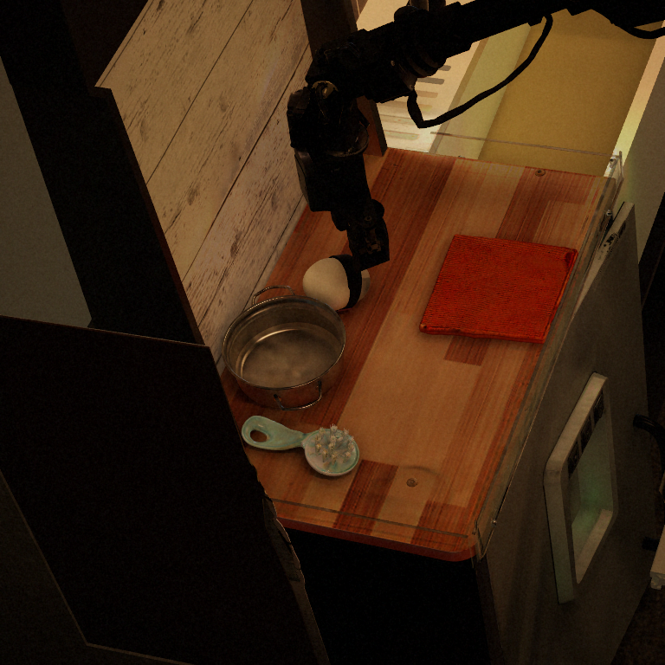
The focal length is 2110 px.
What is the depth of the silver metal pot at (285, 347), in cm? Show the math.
Real size ~ 9.6 cm
Opposite edges: (231, 323), (339, 376)
Apparent size = sqrt((339 - 231)**2 + (376 - 323)**2) = 120 px
Distance from the camera = focal length * real size / apparent size = 2110 * 9.6 / 120 = 168.8 cm
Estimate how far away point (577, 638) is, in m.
1.859
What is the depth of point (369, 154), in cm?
177.4
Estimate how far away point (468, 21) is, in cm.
140.6
